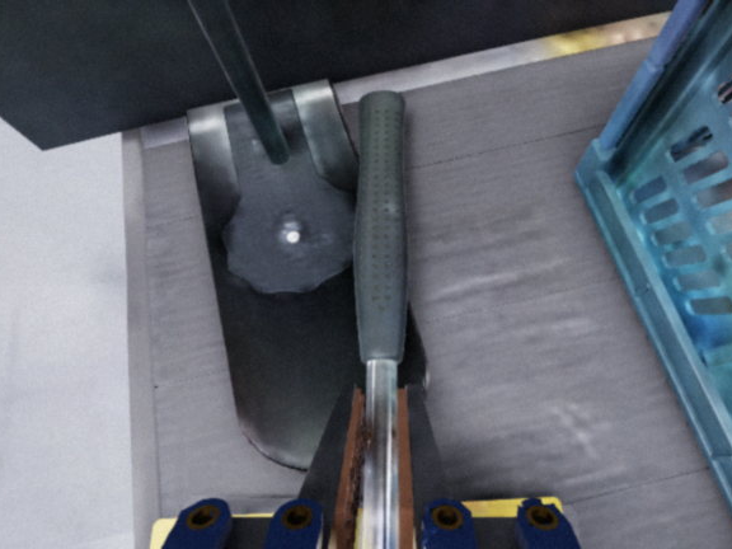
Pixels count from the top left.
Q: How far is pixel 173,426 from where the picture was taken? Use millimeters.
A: 180 millimeters
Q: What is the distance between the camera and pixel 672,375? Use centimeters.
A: 15.9 centimeters
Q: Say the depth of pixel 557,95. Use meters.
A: 0.217 meters
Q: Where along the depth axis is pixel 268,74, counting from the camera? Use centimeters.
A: 22.1 centimeters
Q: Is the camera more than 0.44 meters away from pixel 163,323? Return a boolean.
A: false
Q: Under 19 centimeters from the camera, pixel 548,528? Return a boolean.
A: true
